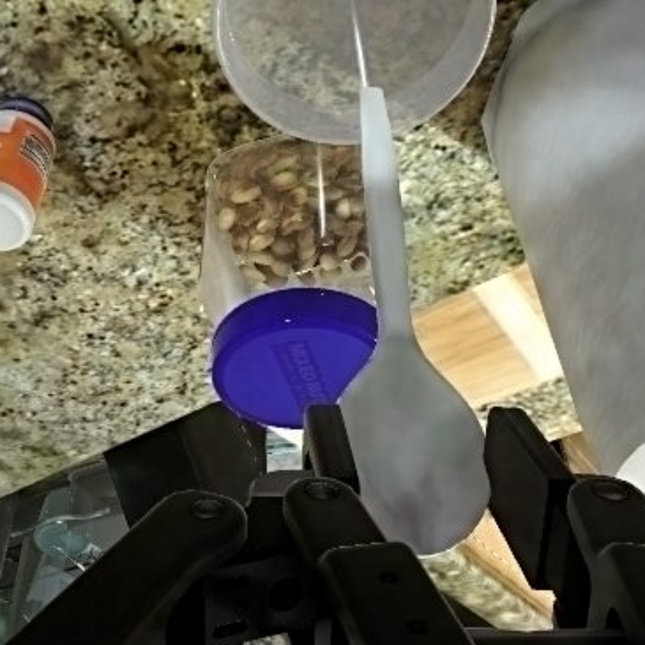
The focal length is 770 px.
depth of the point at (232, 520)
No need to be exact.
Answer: 11 centimeters.
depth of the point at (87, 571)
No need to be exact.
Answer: 10 centimeters.
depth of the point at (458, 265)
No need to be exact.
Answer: 64 centimeters.
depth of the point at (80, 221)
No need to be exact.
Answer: 59 centimeters.
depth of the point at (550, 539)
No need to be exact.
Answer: 14 centimeters.
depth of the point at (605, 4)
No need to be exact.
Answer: 44 centimeters.
